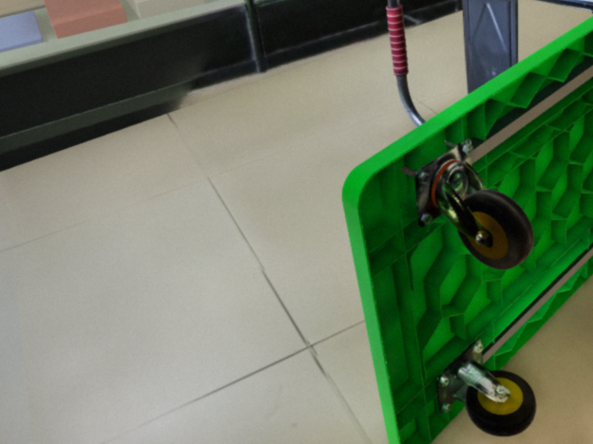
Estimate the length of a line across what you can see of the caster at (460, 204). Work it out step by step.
Actual size: about 14.7 cm
Opposite edges: (429, 162), (509, 268)
Size in the image = sqrt((509 - 429)^2 + (268 - 162)^2) = 133 px
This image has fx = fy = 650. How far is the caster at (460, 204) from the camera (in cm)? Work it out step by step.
Distance = focal length * actual size / size in the image = 650 * 14.7 / 133 = 71.8 cm
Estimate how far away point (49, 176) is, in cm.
163.8
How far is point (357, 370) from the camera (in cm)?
105.2
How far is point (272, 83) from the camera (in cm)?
192.9
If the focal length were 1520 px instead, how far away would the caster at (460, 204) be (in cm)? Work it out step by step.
Distance = focal length * actual size / size in the image = 1520 * 14.7 / 133 = 168.0 cm
